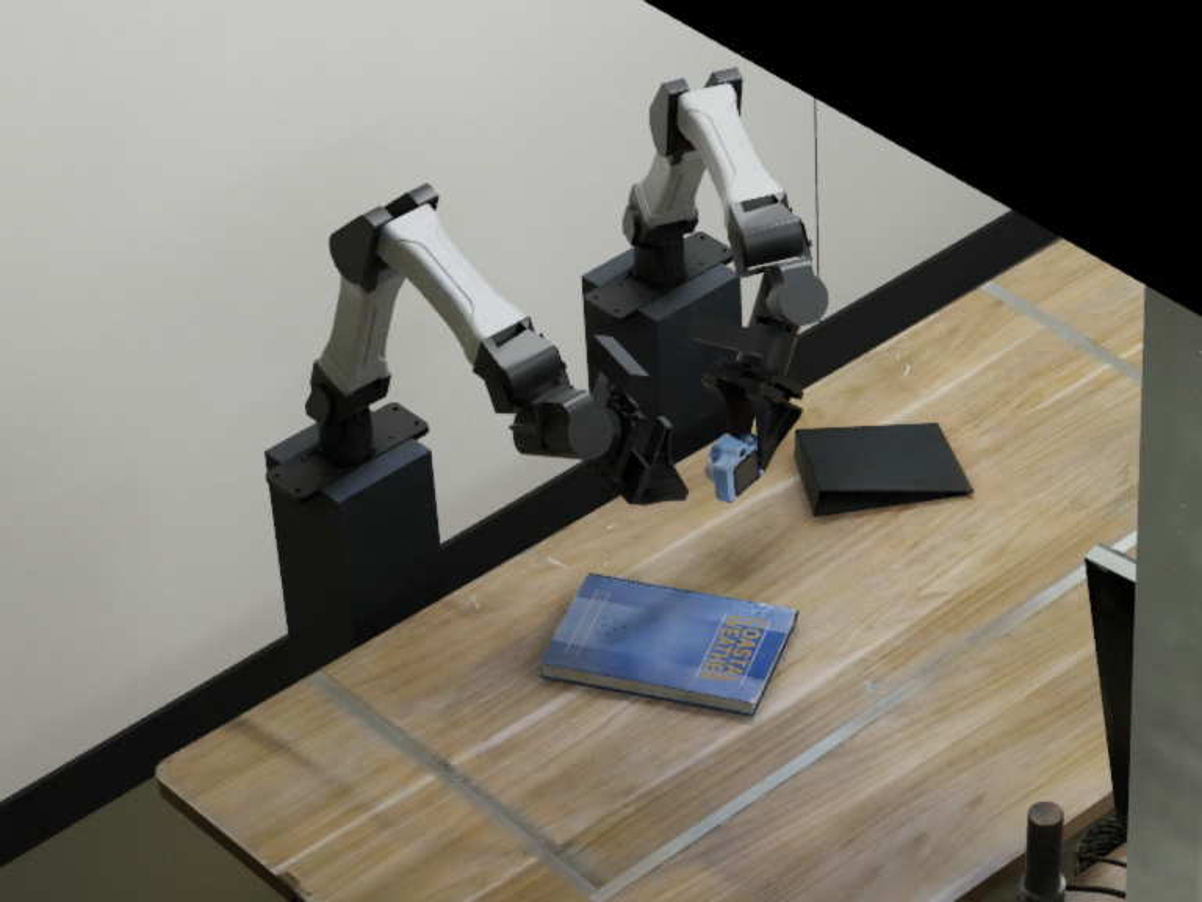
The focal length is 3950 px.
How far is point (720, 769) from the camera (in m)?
4.18
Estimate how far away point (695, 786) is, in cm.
415.8
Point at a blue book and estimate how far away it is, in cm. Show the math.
Location: (698, 628)
Edge pixels: (560, 623), (777, 663)
Apparent size = sqrt((777 - 560)^2 + (663 - 623)^2) = 221 px
True size ≈ 24.7 cm
Distance = focal length * true size / apparent size = 3950 * 24.7 / 221 = 441.5 cm
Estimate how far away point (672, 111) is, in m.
4.51
